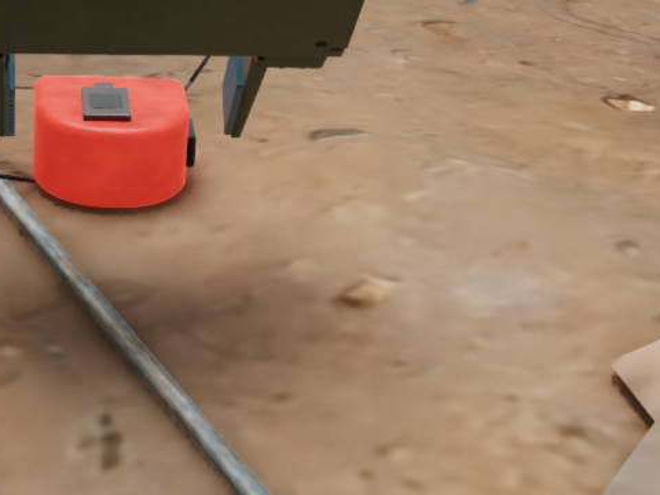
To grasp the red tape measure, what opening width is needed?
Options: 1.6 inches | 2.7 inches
2.7 inches

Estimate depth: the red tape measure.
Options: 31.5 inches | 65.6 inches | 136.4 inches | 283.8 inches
31.5 inches

